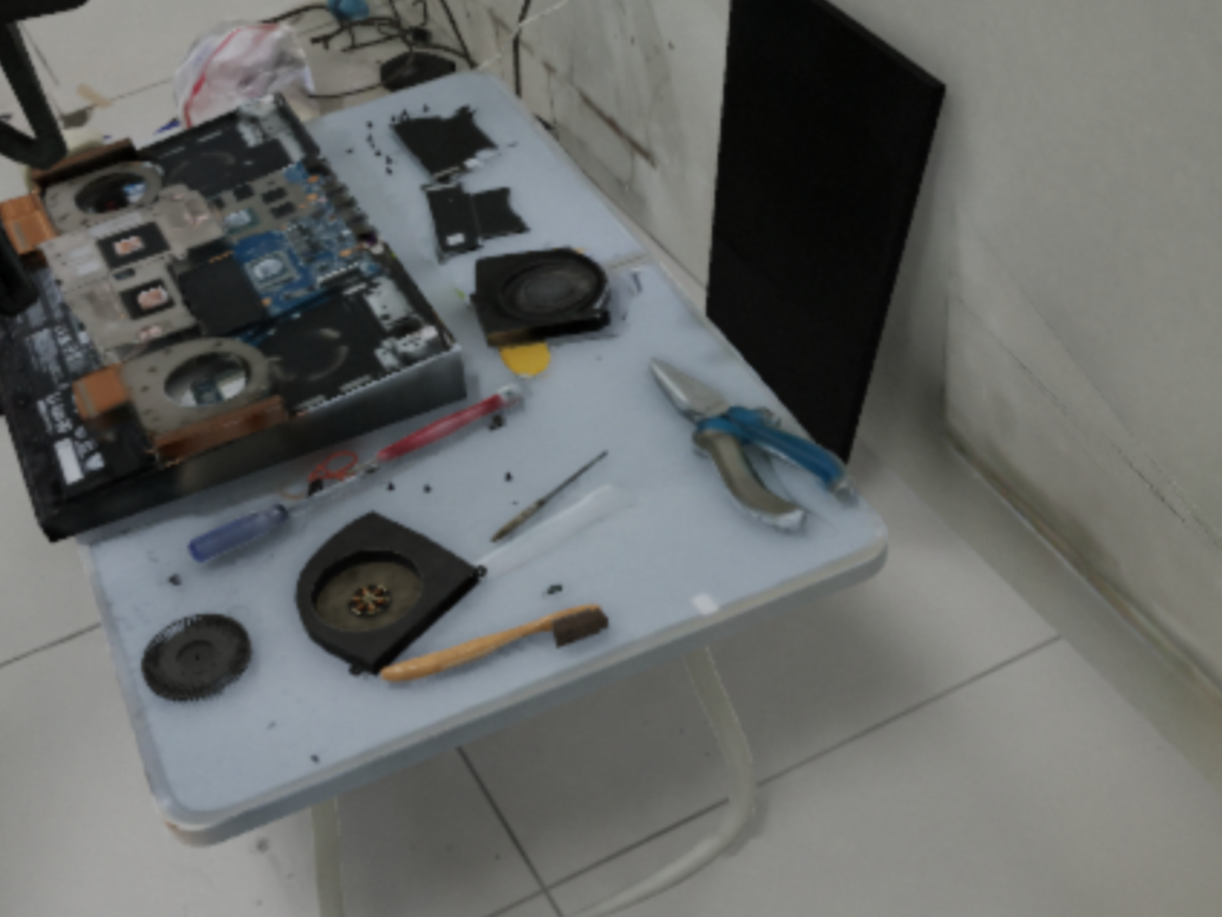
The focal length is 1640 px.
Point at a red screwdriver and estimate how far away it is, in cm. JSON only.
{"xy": [511, 393], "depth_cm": 98.6}
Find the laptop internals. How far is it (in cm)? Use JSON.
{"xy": [116, 258], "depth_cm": 109.5}
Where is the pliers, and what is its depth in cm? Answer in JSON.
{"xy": [727, 454], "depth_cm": 92.0}
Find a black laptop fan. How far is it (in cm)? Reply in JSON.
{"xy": [341, 604], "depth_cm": 89.3}
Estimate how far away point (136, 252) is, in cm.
109.7
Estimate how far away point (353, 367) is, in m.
1.00
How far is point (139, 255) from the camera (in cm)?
109.4
